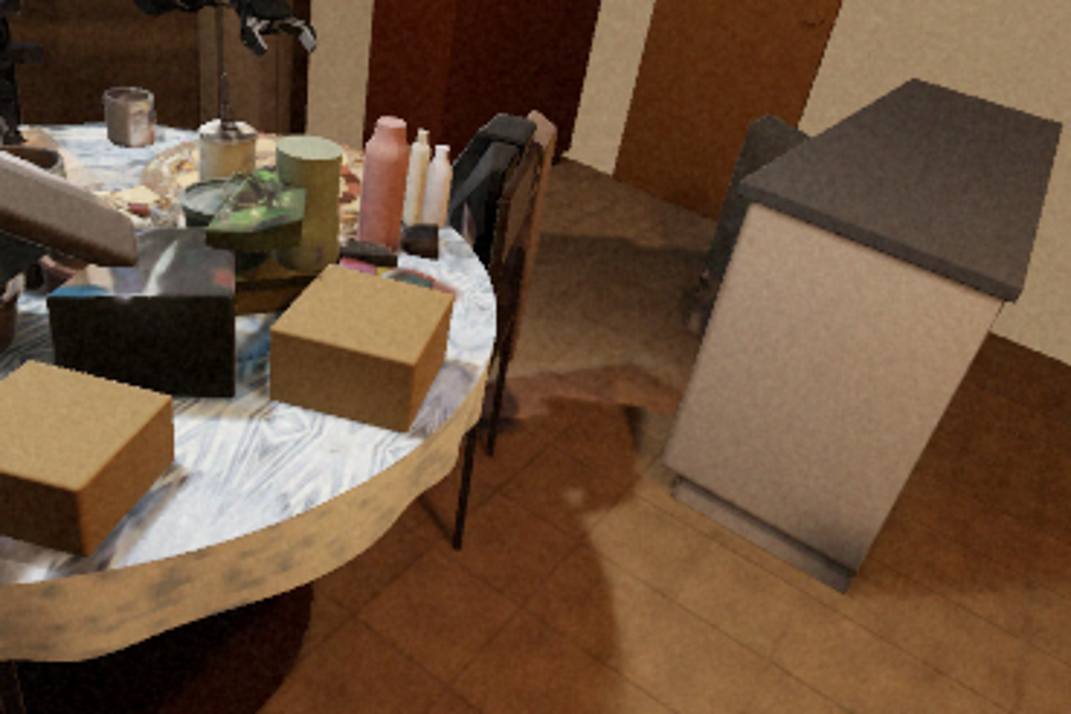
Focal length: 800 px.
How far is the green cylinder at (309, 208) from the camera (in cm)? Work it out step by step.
Actual span ≈ 19.1 cm
Edges: (309, 136), (309, 272)
Span in the image = 272 − 136 = 136 px
Depth = focal length × actual span / span in the image = 800 × 19.1 / 136 = 112.4 cm
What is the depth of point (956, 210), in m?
1.84
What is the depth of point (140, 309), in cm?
88.9
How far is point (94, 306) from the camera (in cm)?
87.8
